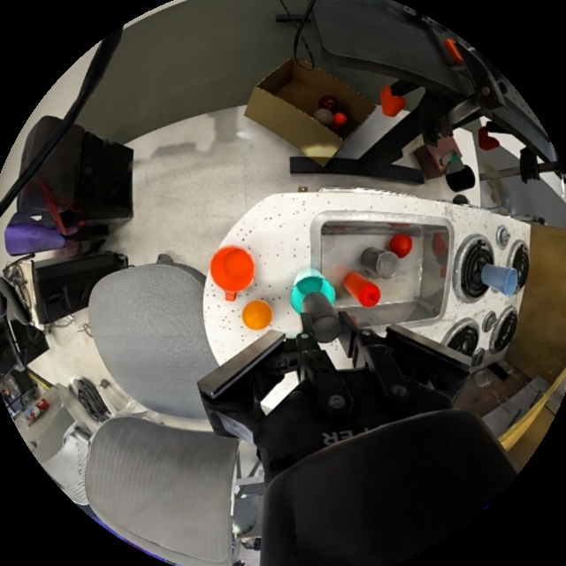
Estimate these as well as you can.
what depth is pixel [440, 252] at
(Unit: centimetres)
It's about 28.8 centimetres away.

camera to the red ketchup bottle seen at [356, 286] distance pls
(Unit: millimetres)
288 millimetres, roughly.

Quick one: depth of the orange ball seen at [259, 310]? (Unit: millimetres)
The camera is 259 millimetres from the orange ball seen at [259, 310].

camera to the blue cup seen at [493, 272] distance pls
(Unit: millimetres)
It's 228 millimetres away.

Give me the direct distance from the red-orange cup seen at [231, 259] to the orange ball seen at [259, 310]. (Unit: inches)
Close to 3.1 inches.

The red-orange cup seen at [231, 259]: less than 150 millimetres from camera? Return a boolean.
False

